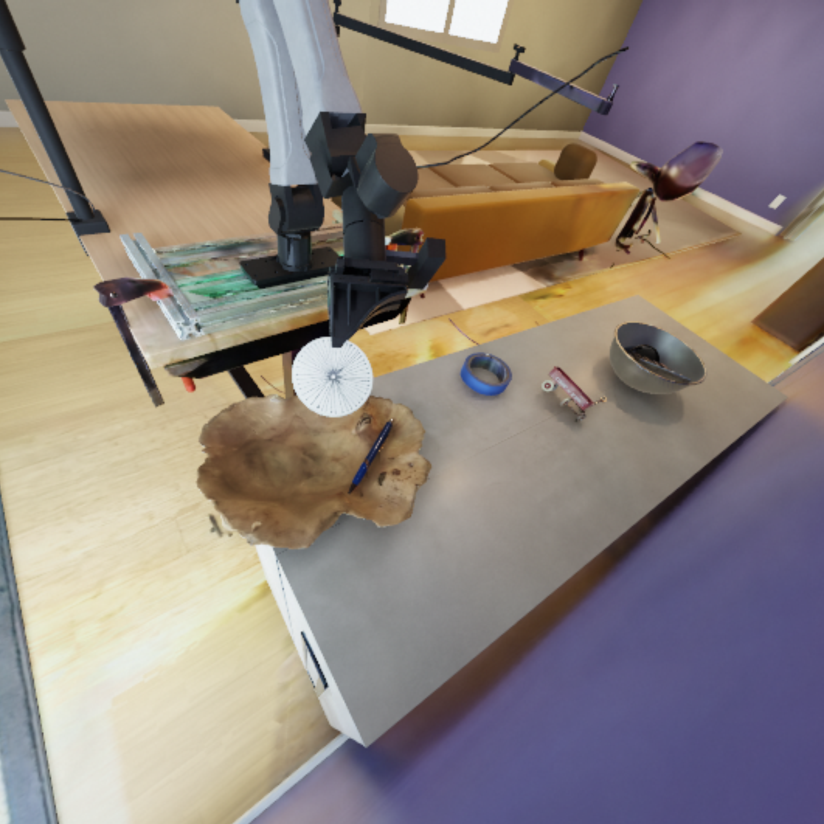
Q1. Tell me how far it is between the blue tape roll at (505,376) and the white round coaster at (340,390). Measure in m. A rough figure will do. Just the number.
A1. 0.38

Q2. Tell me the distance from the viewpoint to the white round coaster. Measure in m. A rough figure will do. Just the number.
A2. 0.47

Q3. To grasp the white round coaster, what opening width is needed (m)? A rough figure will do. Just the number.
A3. 0.10

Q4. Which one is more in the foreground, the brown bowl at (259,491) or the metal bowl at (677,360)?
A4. brown bowl

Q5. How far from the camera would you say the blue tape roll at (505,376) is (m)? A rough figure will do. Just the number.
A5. 0.70

